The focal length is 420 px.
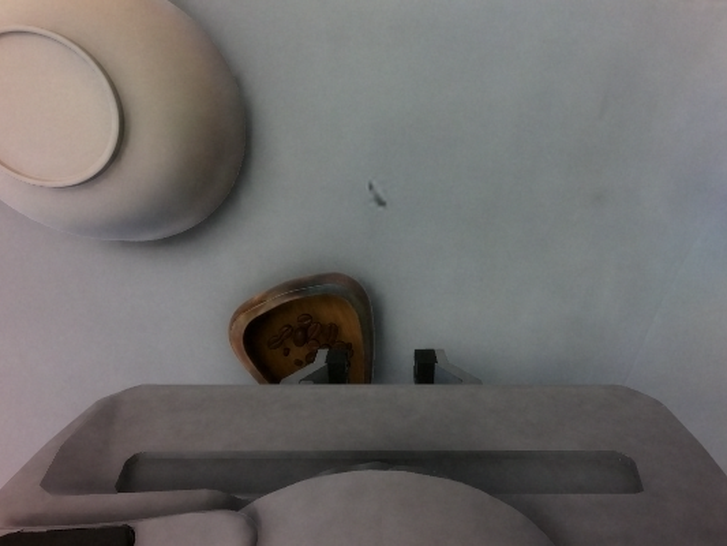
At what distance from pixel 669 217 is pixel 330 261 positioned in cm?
19.9

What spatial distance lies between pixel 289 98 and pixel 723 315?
294 mm

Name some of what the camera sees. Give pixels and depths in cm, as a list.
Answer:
- brown wooden container (341, 309): 23.8 cm

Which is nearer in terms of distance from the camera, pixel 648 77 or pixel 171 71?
pixel 171 71

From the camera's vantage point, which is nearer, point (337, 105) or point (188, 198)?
point (188, 198)

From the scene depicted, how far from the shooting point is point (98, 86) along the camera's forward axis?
0.153 meters

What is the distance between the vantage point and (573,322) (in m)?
0.256

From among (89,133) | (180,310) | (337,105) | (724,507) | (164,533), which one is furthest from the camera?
(180,310)

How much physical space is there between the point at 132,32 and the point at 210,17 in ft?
0.174

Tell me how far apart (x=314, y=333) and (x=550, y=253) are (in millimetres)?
145

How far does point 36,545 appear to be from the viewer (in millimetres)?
80

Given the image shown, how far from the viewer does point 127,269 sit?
231mm

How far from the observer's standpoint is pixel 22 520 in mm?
94

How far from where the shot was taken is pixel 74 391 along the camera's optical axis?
250 millimetres

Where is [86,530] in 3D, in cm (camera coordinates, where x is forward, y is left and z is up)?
(8.1, 5.2, -4.8)

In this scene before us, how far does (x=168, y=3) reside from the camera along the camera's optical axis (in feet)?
0.626

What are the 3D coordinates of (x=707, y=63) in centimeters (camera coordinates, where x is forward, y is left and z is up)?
(21.2, -18.1, 11.0)

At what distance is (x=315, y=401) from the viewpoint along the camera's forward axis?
0.146 m
